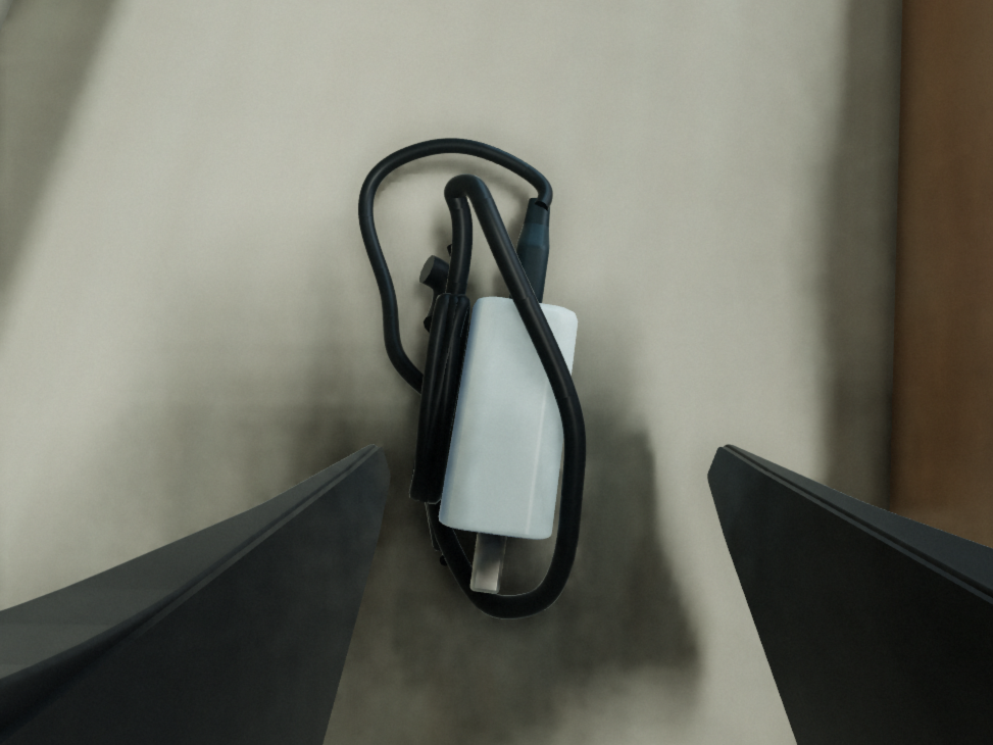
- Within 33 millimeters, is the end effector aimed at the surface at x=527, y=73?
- no
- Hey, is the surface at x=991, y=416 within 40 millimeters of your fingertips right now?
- no
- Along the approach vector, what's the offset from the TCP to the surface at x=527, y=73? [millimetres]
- 107 millimeters
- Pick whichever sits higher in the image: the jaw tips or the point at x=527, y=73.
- the point at x=527, y=73
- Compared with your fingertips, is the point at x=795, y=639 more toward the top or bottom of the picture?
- bottom
